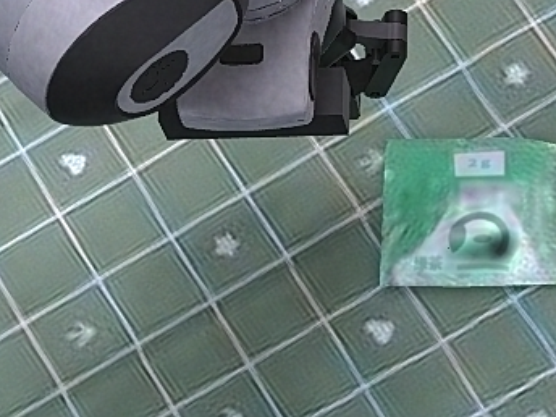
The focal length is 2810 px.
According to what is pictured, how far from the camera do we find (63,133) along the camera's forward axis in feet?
5.412

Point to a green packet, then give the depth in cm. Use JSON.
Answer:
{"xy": [480, 201], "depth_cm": 158.9}

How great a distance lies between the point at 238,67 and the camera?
4.368ft

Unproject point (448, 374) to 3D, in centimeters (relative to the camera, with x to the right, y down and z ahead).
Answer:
(9.5, 9.2, 156.0)

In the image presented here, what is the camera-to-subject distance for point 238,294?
1596 millimetres

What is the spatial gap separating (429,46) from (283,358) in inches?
8.11

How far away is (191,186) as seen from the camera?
63.98 inches

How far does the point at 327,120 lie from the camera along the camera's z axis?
1353 mm

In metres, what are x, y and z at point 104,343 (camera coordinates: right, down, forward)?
(-0.099, 0.077, 1.597)

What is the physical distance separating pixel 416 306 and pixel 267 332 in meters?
0.085

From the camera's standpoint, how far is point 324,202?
1.609 metres

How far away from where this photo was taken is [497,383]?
1554 millimetres

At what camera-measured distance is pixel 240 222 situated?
161.2 centimetres
